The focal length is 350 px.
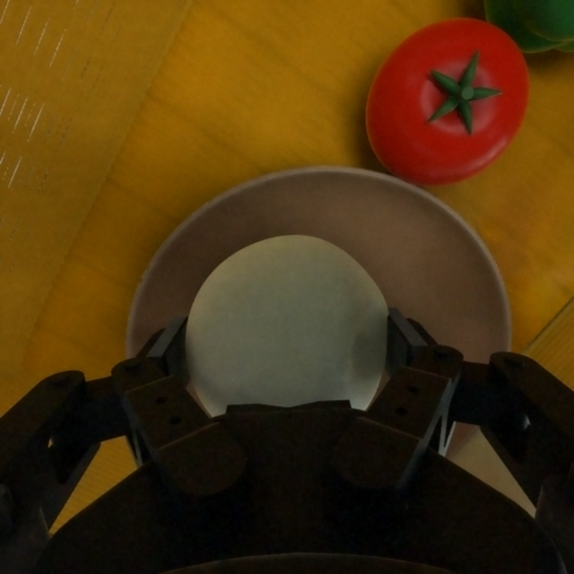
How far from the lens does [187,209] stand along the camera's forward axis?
183 millimetres

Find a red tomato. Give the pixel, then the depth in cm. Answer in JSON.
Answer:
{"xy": [423, 114], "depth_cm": 12.9}

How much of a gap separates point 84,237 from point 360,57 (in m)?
0.164

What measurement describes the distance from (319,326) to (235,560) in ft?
0.261

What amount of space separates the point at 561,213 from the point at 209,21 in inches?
7.97

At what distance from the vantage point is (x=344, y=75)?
167 mm

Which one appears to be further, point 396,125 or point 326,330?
point 396,125

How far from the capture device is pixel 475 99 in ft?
0.408

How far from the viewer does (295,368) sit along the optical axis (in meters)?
0.105

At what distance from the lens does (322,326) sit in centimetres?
10.7

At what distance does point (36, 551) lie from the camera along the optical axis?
62 millimetres

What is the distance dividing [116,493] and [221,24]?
0.183 metres

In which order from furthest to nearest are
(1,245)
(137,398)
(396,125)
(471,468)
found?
(471,468) → (1,245) → (396,125) → (137,398)

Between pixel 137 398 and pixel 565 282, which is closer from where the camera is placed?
pixel 137 398

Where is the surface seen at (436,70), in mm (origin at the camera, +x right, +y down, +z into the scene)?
(53, -76, 125)

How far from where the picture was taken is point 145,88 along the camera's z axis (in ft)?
0.544

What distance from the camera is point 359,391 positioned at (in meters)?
0.120

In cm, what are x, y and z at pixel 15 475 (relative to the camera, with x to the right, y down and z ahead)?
(-5.6, 3.9, 7.3)
